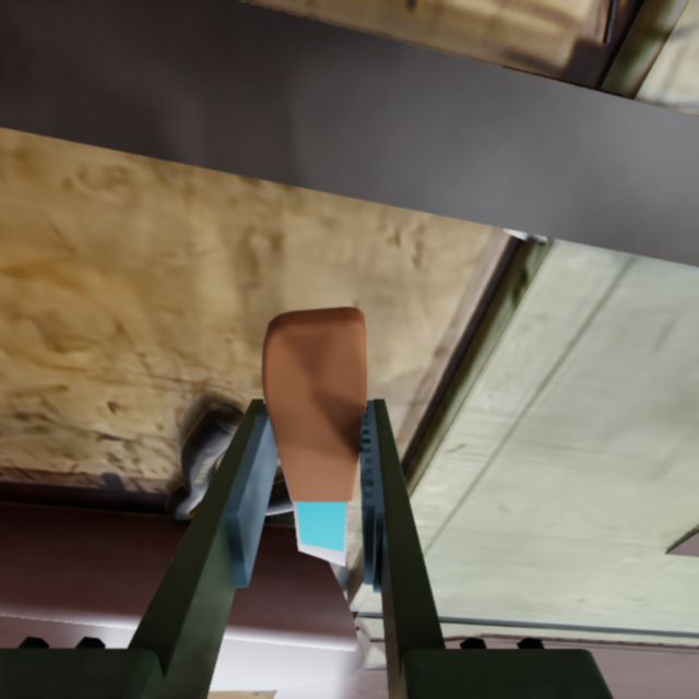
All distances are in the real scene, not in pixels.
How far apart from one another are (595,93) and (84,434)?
0.315 metres

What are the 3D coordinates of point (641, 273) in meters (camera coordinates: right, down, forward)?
(0.121, -0.031, 0.182)

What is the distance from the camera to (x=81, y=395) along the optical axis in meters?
0.258

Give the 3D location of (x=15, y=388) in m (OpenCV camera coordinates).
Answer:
(-0.192, 0.022, 0.253)

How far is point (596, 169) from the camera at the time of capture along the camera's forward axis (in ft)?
0.497

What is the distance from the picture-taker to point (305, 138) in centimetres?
14.5

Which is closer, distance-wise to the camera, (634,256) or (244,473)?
(244,473)

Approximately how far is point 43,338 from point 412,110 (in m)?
0.213

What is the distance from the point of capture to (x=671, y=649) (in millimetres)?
509

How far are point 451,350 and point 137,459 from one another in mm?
222

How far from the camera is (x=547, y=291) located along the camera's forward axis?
18.7cm

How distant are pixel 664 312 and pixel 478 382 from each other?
0.086 metres

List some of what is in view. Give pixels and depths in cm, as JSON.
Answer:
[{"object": "brown-handled knife", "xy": [314, 445], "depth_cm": 13.5}]

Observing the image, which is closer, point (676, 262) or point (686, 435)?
point (676, 262)

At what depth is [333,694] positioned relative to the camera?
64.5 cm

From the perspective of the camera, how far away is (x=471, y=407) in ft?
0.774

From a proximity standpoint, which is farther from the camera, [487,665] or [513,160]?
[513,160]

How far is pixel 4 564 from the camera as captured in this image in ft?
0.894
